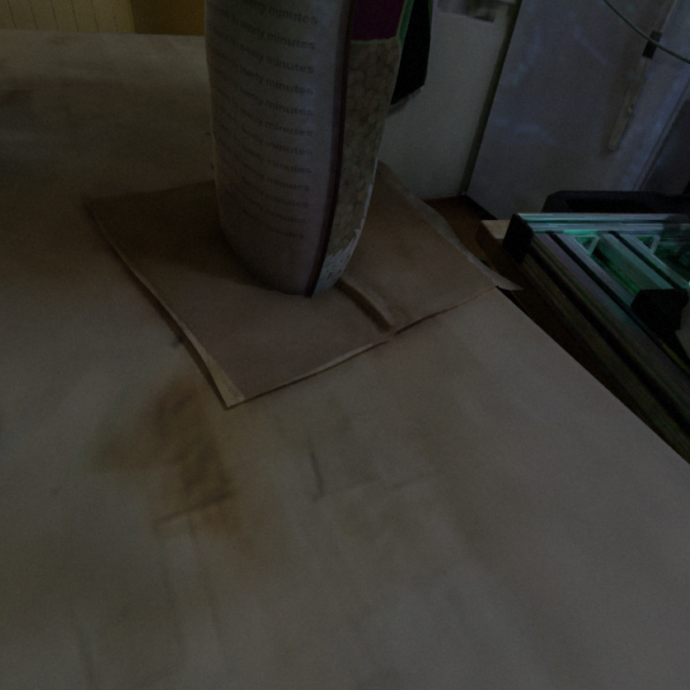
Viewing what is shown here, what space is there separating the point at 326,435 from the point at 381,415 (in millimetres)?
23

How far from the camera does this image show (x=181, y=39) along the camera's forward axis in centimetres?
57.4

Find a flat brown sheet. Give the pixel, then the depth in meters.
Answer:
(250, 354), 0.194 meters

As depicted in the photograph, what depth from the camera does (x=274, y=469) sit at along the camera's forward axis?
0.160 m

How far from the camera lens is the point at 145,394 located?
0.584 ft

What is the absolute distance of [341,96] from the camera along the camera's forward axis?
179 millimetres

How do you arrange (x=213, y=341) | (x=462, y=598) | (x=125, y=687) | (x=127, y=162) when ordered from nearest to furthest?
1. (x=125, y=687)
2. (x=462, y=598)
3. (x=213, y=341)
4. (x=127, y=162)

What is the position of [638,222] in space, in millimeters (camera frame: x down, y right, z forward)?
(-137, 328, 545)

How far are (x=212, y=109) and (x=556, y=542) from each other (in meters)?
0.223

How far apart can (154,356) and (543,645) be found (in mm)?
162

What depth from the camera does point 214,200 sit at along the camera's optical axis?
28.6cm

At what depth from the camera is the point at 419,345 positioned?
21.5 centimetres

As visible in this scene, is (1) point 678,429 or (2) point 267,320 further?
(1) point 678,429

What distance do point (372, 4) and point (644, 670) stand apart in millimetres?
215

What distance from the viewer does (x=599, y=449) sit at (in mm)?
181

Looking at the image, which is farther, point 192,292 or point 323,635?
point 192,292

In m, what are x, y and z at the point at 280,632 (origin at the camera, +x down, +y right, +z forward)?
(0.074, -0.016, 0.124)

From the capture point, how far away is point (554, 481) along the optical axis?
168mm
